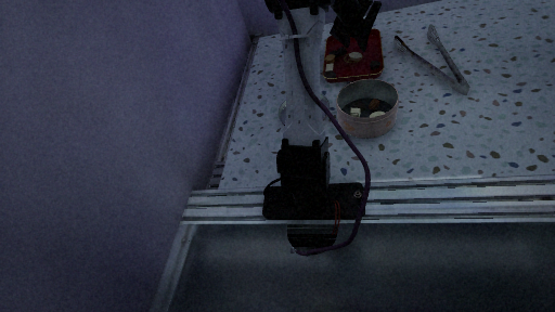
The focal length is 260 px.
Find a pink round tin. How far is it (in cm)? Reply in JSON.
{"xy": [376, 88], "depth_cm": 63.8}
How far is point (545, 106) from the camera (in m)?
0.54
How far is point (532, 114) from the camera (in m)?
0.53
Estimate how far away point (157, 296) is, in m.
0.49
